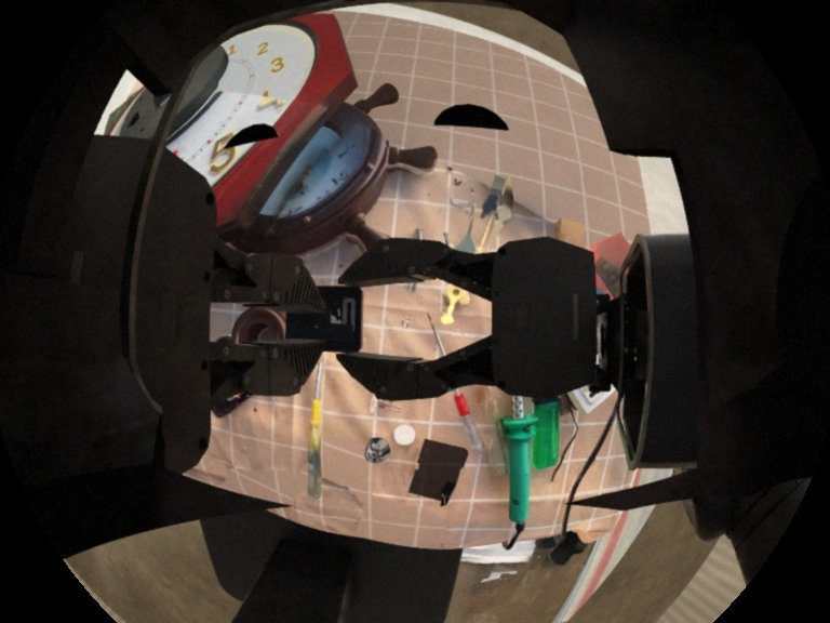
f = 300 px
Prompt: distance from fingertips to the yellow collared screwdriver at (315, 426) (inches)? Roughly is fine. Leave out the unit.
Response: 4

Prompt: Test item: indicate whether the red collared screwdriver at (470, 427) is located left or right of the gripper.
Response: right

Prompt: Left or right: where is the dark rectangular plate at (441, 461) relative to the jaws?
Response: right

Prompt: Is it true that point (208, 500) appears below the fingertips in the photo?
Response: yes

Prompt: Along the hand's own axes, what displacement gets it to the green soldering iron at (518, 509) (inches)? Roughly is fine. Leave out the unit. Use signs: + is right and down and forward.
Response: 7, 7, 2

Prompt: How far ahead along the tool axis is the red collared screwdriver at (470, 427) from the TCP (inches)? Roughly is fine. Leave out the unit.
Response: 2

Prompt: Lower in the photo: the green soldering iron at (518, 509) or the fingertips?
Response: the green soldering iron at (518, 509)

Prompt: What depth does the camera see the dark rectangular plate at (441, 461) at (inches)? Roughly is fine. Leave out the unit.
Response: 10

